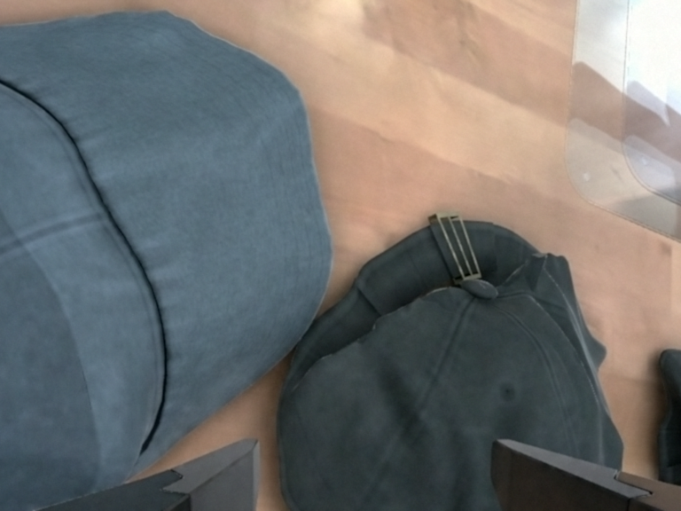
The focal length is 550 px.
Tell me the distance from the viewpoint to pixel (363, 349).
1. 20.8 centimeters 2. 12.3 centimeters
1
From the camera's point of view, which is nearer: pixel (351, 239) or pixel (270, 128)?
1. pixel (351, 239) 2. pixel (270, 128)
2
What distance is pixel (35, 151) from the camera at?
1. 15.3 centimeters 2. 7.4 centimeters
1
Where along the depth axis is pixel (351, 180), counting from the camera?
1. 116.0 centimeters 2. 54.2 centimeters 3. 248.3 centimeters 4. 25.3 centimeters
4
